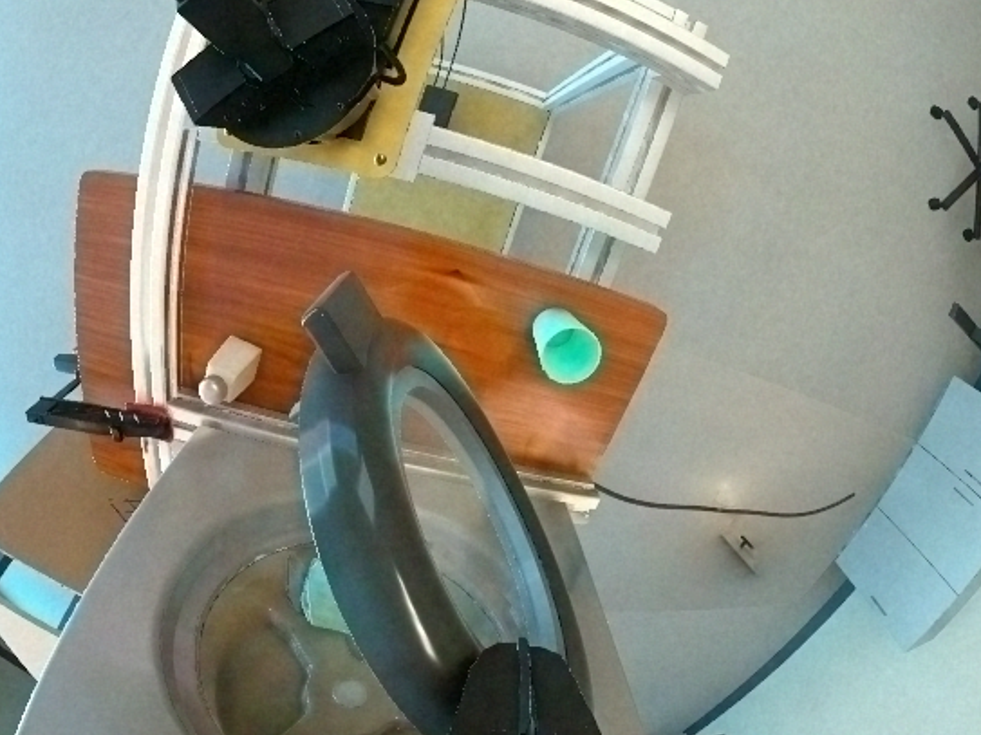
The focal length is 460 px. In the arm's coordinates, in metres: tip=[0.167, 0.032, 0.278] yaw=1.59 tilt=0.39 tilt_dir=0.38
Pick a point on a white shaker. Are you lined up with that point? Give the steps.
White shaker: at (223, 365)
Spot straight below the gripper: (470, 319)
Gap right in the picture ~ -0.216 m
Gap up in the picture ~ -0.005 m
Picture right, in the arm's axes = (cos(yaw), sin(yaw)) = (cos(1.59), sin(1.59)) = (-0.019, 1.000)
Picture up, in the arm's axes = (-sin(yaw), cos(yaw)) = (-1.000, -0.019)
Move = gap right * picture right + gap up * picture up = -0.216 * (-0.019, 1.000) + (-0.005) * (-1.000, -0.019) = (0.009, -0.216) m
Target = tip + move = (0.167, 0.032) + (0.009, -0.216) = (0.176, -0.184) m
Length of the move = sqrt(0.009**2 + (-0.216)**2) = 0.216 m
Lined up (within 0.02 m)? 0.216 >= 0.02, so no
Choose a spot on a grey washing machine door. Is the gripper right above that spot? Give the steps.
Grey washing machine door: at (407, 524)
Spot straight below the gripper: (470, 319)
Gap right in the picture ~ -0.030 m
Gap up in the picture ~ 0.042 m, ignoring height (the point only appears below the landing spot because of the viewpoint)
Picture right, in the arm's axes = (cos(yaw), sin(yaw)) = (cos(1.59), sin(1.59)) = (-0.019, 1.000)
Picture up, in the arm's axes = (-sin(yaw), cos(yaw)) = (-1.000, -0.019)
Move = gap right * picture right + gap up * picture up = -0.030 * (-0.019, 1.000) + 0.042 * (-1.000, -0.019) = (-0.041, -0.031) m
Target = tip + move = (0.167, 0.032) + (-0.041, -0.031) = (0.126, 0.001) m
Length of the move = sqrt((-0.041)**2 + (-0.031)**2) = 0.051 m
Lined up (within 0.02 m)? 0.051 >= 0.02, so no
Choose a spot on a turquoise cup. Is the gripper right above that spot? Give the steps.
Turquoise cup: at (560, 360)
Spot straight below the gripper: (470, 319)
Gap right in the picture ~ 0.076 m
Gap up in the picture ~ -0.031 m
Picture right, in the arm's axes = (cos(yaw), sin(yaw)) = (cos(1.59), sin(1.59)) = (-0.019, 1.000)
Picture up, in the arm's axes = (-sin(yaw), cos(yaw)) = (-1.000, -0.019)
Move = gap right * picture right + gap up * picture up = 0.076 * (-0.019, 1.000) + (-0.031) * (-1.000, -0.019) = (0.030, 0.077) m
Target = tip + move = (0.167, 0.032) + (0.030, 0.077) = (0.197, 0.109) m
Length of the move = sqrt(0.030**2 + 0.077**2) = 0.083 m
Lined up (within 0.02 m)? 0.083 >= 0.02, so no
